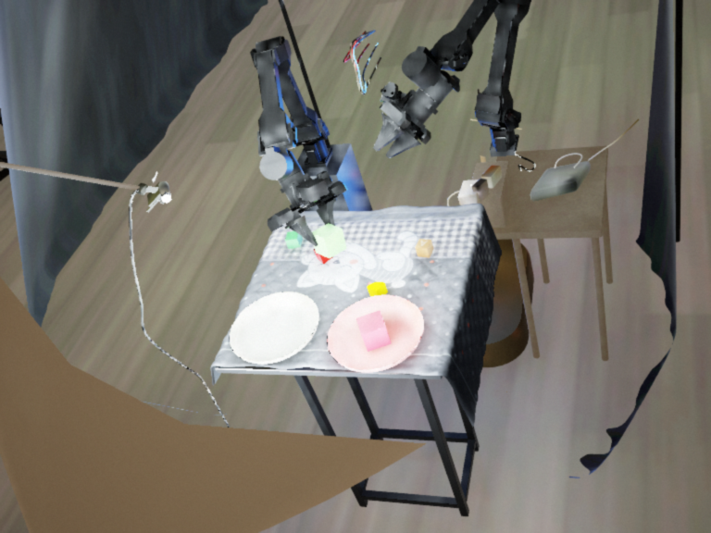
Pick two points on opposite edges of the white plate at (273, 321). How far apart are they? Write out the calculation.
Physical span ~ 19.8 cm
Opposite edges: (231, 349), (316, 307)
Span in the image = sqrt((316 - 231)**2 + (349 - 307)**2) = 95 px
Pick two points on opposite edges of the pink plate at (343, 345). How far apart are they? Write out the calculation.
Physical span ~ 19.6 cm
Opposite edges: (327, 333), (423, 333)
Span in the image = 423 - 327 = 96 px
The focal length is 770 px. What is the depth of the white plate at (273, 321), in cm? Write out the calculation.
Depth = focal length * physical span / span in the image = 770 * 19.8 / 95 = 160.5 cm
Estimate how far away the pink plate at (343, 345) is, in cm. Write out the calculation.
Depth = focal length * physical span / span in the image = 770 * 19.6 / 96 = 157.2 cm
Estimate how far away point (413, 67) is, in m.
1.535
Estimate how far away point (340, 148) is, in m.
2.093
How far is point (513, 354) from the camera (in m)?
2.343
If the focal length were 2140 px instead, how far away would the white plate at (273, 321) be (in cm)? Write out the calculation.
Depth = focal length * physical span / span in the image = 2140 * 19.8 / 95 = 446.0 cm
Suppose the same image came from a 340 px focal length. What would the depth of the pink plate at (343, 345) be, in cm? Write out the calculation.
Depth = focal length * physical span / span in the image = 340 * 19.6 / 96 = 69.4 cm
